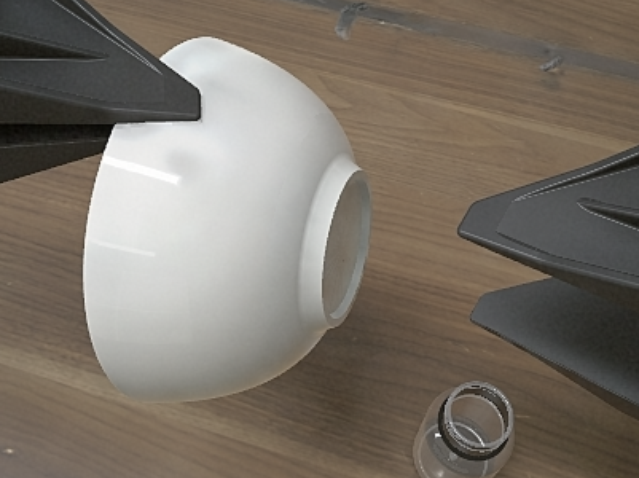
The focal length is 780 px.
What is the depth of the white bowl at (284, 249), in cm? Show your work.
Physical size ≈ 12.1 cm
Edges: (185, 401), (270, 62)
Size in the image = sqrt((270 - 185)^2 + (401 - 62)^2) = 349 px
Depth = focal length * physical size / size in the image = 780 * 12.1 / 349 = 27.0 cm
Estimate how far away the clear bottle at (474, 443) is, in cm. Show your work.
Physical size ≈ 4.6 cm
Edges: (424, 418), (508, 460)
Size in the image = sqrt((508 - 424)^2 + (460 - 418)^2) = 94 px
Depth = focal length * physical size / size in the image = 780 * 4.6 / 94 = 38.2 cm
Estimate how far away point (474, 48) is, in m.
0.624
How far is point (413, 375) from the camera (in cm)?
47.0
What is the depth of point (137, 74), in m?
0.247
